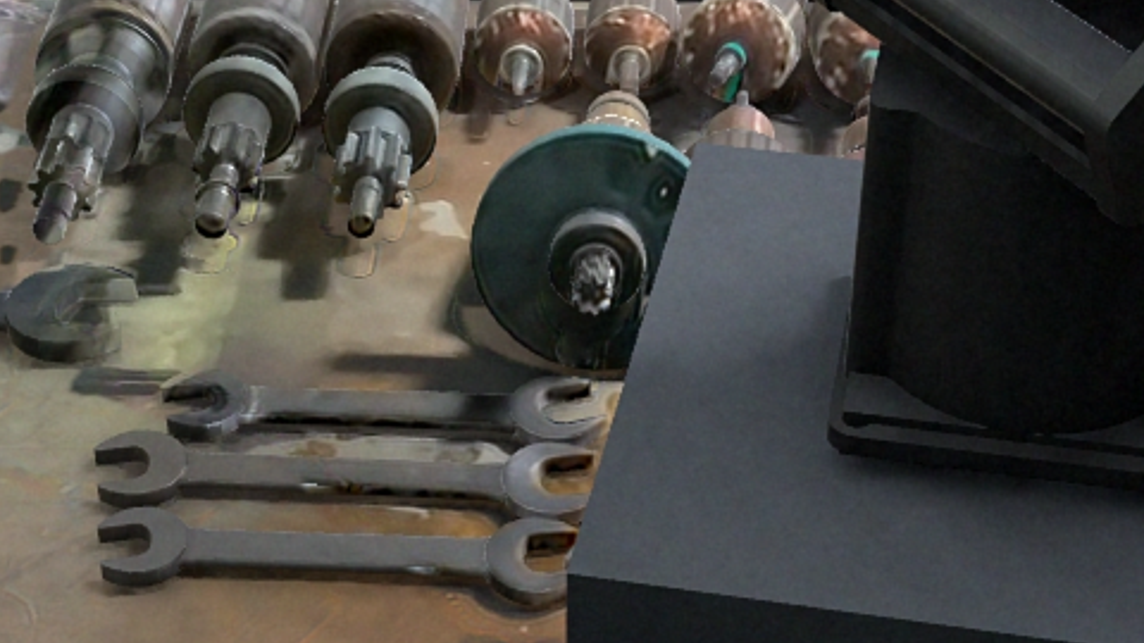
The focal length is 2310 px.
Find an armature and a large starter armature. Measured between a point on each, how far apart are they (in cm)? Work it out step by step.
Armature: at (628, 20), depth ≈ 85.5 cm
Large starter armature: at (239, 29), depth ≈ 82.8 cm
Gap across the image ≈ 14.0 cm
Depth gap = 85.5 - 82.8 = 2.7 cm
Total distance = √(gap across the image² + depth gap²) = √(14.0² + 2.7²) = 14.3 cm
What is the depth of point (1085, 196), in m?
0.367
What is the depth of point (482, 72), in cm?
87.0
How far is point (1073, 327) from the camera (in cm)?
38.4
